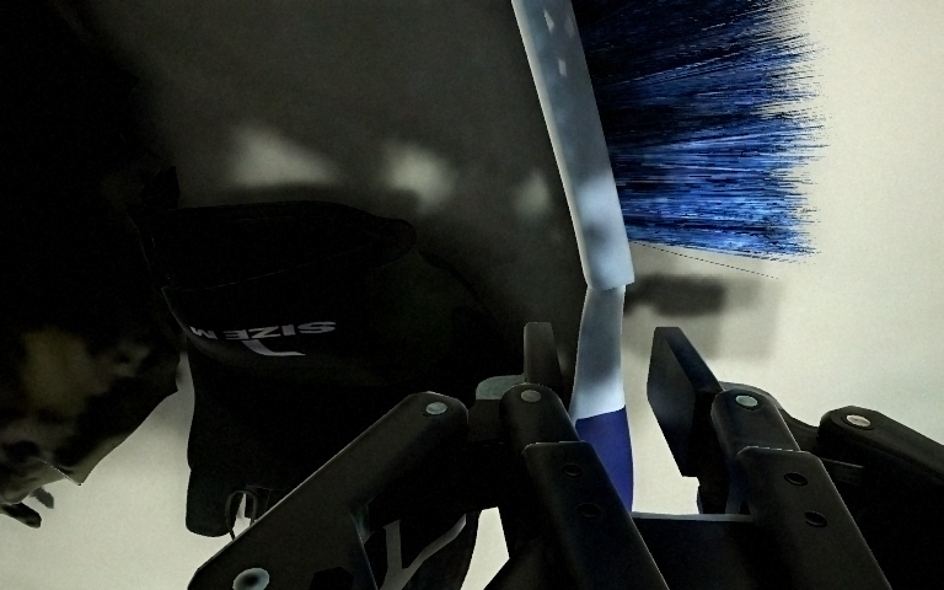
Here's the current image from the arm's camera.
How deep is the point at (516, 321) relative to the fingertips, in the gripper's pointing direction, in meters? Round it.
0.04 meters
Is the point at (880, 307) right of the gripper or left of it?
Right
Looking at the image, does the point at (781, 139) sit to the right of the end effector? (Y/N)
Y
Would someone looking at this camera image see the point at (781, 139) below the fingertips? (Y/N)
N
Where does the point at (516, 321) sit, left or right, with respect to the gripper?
Left
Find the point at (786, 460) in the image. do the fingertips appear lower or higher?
Higher
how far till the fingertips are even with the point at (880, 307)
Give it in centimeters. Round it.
4 centimeters
